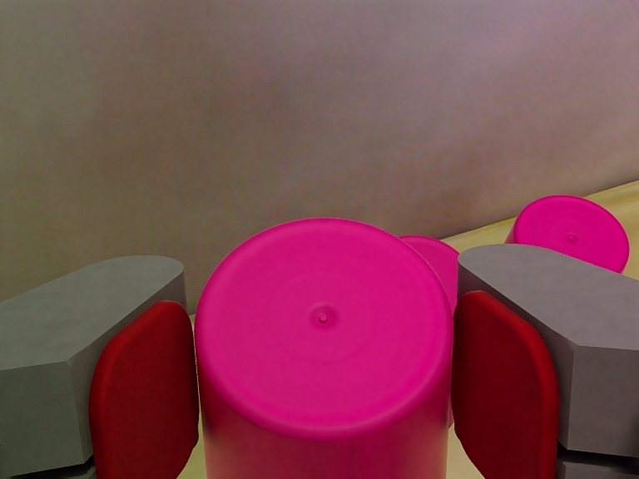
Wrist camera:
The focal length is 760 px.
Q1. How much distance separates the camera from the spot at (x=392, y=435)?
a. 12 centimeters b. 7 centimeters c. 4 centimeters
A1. a.

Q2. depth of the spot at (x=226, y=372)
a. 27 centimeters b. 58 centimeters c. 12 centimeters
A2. c.

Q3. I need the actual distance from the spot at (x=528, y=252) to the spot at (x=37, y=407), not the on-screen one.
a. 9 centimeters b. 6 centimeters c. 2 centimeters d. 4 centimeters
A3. a.

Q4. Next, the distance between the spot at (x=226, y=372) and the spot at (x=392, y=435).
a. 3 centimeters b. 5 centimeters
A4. a.

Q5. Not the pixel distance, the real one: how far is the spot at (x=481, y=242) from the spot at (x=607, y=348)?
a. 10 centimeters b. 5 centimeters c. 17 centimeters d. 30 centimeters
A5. d.

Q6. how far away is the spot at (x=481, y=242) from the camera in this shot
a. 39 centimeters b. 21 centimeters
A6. a.

